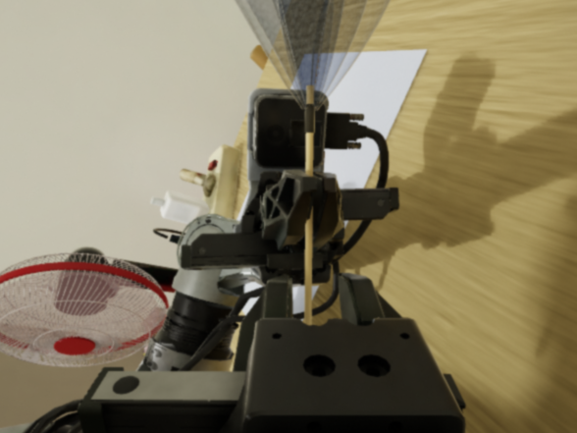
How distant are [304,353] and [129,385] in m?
0.039

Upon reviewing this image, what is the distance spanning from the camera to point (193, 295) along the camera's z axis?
1.010 feet

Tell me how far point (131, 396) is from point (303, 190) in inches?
3.40

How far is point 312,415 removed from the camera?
0.065 metres

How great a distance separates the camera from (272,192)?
0.178 metres

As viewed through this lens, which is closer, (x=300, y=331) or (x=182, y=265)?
(x=300, y=331)

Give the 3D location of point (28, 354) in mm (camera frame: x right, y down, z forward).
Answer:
(-584, 311, 919)

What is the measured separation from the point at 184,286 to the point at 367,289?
0.208 m

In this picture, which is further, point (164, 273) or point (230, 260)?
point (164, 273)

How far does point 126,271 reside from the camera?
87.9cm

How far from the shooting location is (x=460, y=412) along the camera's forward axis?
65mm

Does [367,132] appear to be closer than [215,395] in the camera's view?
No

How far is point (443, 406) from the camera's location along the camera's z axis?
0.066 meters

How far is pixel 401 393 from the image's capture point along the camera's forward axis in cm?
6.8

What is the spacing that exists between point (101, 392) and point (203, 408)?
2.2 centimetres

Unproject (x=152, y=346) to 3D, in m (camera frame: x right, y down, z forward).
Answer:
(-0.103, 0.098, 0.309)

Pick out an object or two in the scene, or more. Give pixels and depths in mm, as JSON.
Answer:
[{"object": "white charger", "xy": [174, 205], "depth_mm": 551}, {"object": "standing fan", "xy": [92, 298], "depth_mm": 912}]

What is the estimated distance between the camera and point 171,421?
84 millimetres
